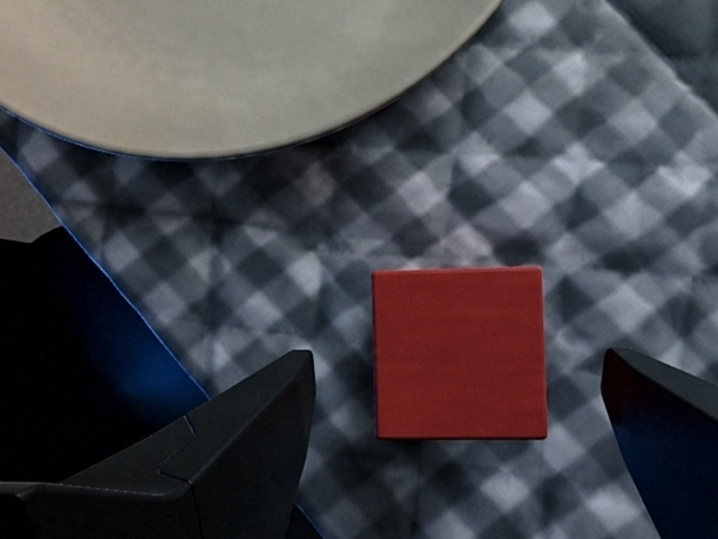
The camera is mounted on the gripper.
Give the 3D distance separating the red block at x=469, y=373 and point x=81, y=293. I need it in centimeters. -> about 73.0 cm
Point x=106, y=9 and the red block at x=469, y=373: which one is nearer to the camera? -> the red block at x=469, y=373
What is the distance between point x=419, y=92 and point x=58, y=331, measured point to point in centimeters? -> about 70.6 cm
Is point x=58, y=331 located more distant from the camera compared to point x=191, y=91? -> yes
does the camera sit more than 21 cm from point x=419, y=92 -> no
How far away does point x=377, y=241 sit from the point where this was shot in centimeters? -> about 16.3 cm
